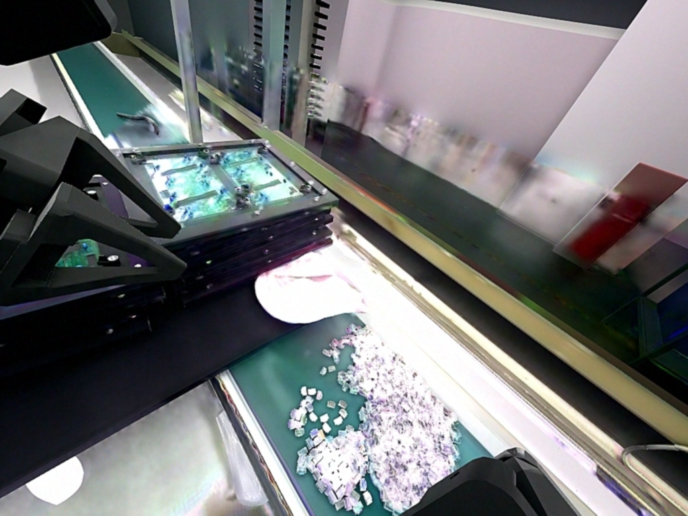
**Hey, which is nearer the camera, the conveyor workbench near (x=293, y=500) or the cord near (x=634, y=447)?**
the conveyor workbench

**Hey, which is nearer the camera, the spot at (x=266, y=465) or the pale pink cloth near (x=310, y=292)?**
the spot at (x=266, y=465)

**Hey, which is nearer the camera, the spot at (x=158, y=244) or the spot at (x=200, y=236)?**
the spot at (x=158, y=244)

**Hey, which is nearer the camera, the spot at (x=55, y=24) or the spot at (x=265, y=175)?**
the spot at (x=55, y=24)

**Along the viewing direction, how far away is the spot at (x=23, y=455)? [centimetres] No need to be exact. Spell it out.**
twenty-one centimetres

